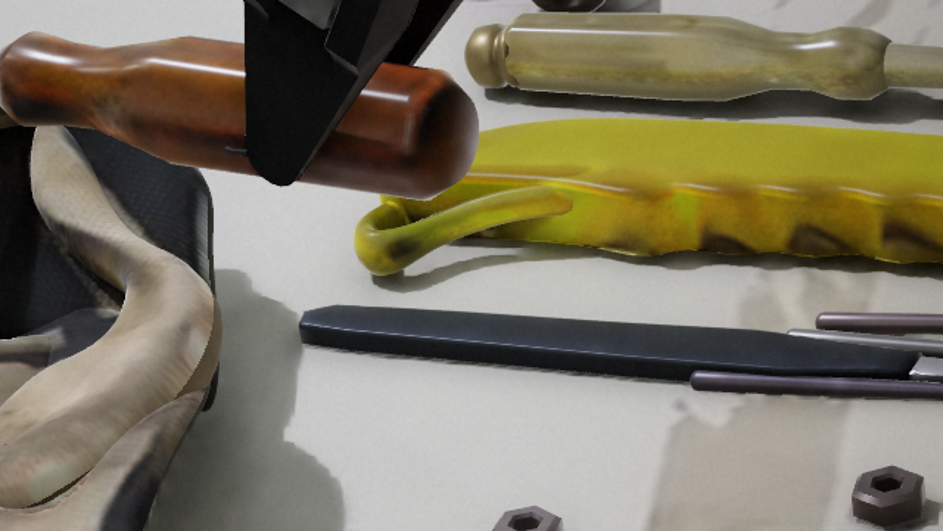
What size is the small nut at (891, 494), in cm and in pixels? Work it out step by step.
Real size ≈ 1.2 cm
Edge pixels: (851, 505), (925, 486)
Size in pixels = √((925 − 851)² + (505 − 486)²) = 76 px
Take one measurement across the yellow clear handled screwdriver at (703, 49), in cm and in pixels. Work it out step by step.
Real size ≈ 1.6 cm
Edge pixels: (703, 14), (703, 99)
Size in pixels = 99 − 14 = 85 px
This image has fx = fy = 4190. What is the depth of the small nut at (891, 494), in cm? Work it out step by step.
Depth = focal length × real size / size in pixels = 4190 × 1.2 / 76 = 66.2 cm
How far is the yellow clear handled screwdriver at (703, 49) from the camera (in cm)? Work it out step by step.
Depth = focal length × real size / size in pixels = 4190 × 1.6 / 85 = 78.9 cm
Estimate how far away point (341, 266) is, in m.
0.77
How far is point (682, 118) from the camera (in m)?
0.80
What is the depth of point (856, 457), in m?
0.68
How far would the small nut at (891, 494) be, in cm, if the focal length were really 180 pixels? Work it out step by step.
Depth = focal length × real size / size in pixels = 180 × 1.2 / 76 = 2.8 cm
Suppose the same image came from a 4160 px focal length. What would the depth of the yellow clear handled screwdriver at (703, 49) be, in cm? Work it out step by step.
Depth = focal length × real size / size in pixels = 4160 × 1.6 / 85 = 78.3 cm
